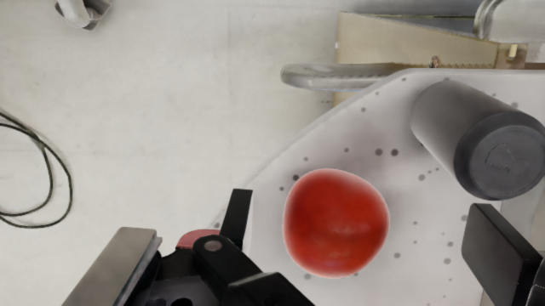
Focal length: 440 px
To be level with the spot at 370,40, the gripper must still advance 0.30 m.
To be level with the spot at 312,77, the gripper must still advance 0.13 m.
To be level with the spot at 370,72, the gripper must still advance 0.14 m.
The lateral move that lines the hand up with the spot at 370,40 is 0.05 m to the right.
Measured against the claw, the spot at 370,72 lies right.
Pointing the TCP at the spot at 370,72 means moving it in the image up.
